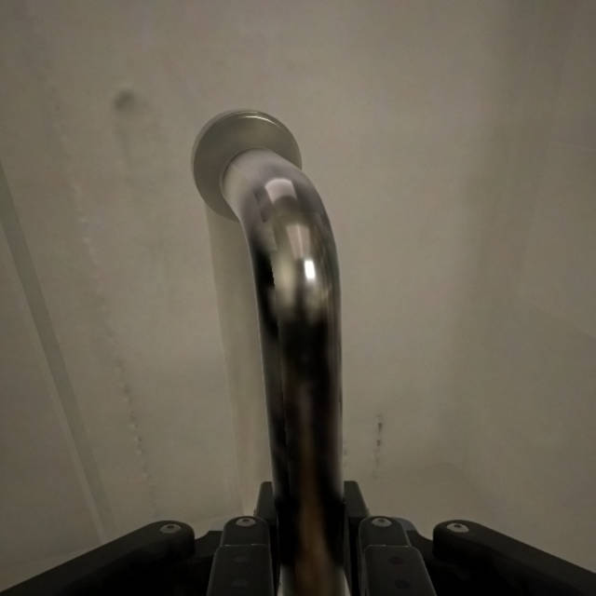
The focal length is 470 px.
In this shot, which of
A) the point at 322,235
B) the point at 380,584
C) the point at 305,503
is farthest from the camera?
the point at 305,503

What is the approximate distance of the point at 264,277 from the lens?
0.11 meters

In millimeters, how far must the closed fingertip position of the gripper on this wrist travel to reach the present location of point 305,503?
41

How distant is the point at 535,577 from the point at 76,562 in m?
0.09

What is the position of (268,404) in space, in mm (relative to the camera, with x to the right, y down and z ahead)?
(-8, 28, 121)

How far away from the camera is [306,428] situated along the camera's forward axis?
118mm

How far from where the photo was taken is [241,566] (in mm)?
89

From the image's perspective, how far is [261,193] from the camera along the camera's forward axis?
0.11m

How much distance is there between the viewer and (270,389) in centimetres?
11.8

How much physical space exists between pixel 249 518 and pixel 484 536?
59 mm

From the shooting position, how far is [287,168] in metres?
0.11

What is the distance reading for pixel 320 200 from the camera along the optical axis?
113mm

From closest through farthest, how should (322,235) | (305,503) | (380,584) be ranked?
(380,584)
(322,235)
(305,503)

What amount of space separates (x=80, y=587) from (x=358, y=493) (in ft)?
0.28

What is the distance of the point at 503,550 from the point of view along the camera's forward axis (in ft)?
0.34

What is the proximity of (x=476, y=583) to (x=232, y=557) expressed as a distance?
0.195 ft

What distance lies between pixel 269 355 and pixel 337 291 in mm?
23

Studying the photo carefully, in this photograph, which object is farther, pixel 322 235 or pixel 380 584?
pixel 322 235

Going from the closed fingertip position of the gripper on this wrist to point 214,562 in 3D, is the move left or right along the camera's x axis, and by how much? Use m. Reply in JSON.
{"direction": "left", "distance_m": 0.020}

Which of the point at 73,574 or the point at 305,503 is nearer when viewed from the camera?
the point at 73,574

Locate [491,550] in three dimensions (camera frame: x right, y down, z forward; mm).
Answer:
(43, 56, 103)

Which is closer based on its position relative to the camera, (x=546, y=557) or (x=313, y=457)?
(x=546, y=557)

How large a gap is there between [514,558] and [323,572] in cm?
6.0

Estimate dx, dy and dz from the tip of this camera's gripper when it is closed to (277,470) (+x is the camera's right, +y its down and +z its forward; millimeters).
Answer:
(-9, -28, -37)

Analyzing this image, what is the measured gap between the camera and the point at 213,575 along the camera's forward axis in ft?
0.28

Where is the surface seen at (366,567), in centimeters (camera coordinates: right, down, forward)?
(1.3, 5.3, 9.1)
